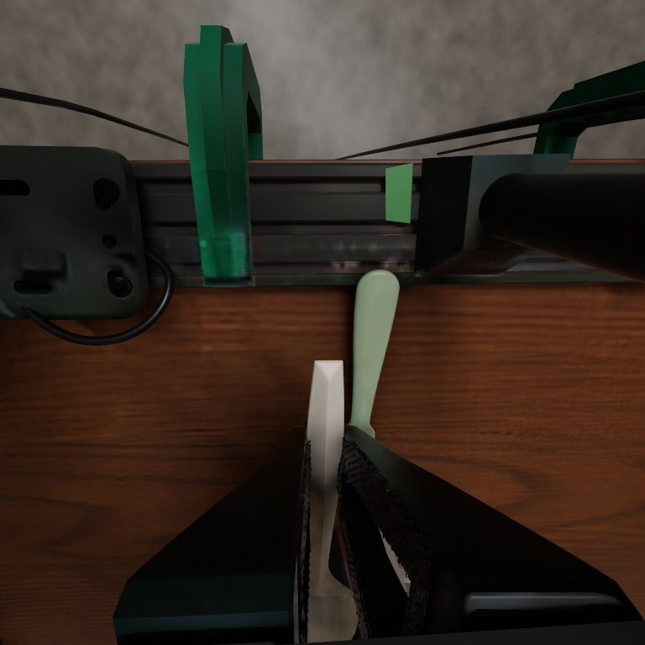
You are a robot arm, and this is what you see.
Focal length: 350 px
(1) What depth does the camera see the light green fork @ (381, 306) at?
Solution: 18.3 centimeters, roughly.
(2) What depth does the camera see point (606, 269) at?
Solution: 9.4 centimeters, roughly.
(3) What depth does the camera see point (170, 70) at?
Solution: 73.9 centimeters, roughly.
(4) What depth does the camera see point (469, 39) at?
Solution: 78.6 centimeters, roughly.
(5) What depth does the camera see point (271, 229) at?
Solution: 17.4 centimeters, roughly.
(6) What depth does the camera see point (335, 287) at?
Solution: 20.3 centimeters, roughly.
